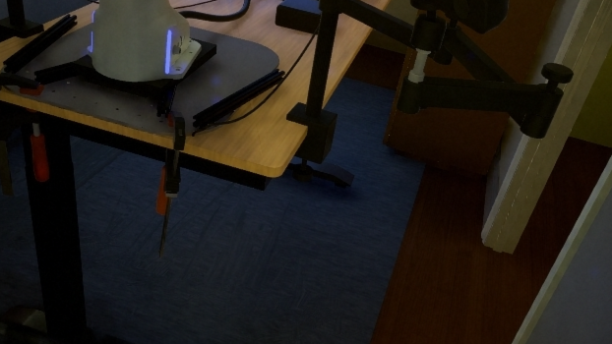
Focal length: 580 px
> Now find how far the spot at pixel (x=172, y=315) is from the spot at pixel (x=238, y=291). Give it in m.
0.21
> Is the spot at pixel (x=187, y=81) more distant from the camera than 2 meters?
Nope
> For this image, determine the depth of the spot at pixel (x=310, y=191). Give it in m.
2.19
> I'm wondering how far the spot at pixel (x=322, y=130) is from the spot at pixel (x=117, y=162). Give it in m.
1.33
